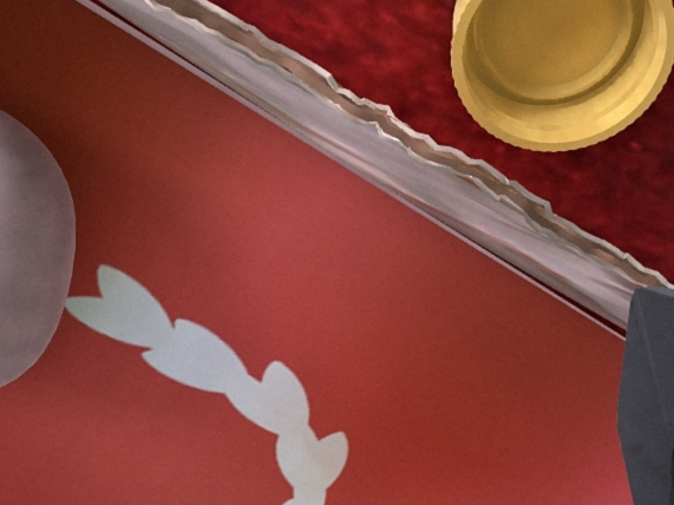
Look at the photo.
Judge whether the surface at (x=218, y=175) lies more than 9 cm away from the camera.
yes
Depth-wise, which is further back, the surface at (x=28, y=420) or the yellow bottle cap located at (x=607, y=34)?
surface at (x=28, y=420)
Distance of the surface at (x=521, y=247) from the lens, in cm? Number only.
14
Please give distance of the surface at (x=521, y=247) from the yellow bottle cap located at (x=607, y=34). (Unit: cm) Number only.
4
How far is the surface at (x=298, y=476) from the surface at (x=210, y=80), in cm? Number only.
9
